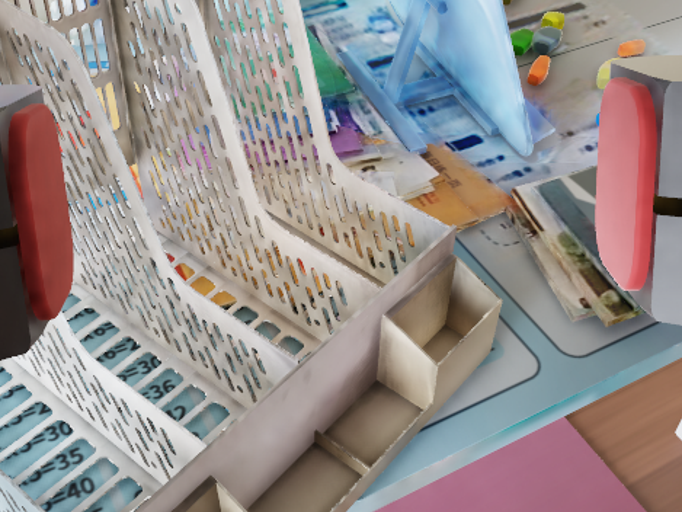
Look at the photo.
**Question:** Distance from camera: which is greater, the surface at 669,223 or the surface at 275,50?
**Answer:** The more distant is the surface at 275,50.

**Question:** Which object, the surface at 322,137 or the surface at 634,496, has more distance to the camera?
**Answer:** The surface at 634,496, I'd say.

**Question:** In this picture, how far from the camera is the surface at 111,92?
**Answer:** Roughly 89.1cm.

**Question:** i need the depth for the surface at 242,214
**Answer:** Somewhere near 63.1cm.

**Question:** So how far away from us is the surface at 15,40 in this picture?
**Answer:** I'd say 53.1cm.

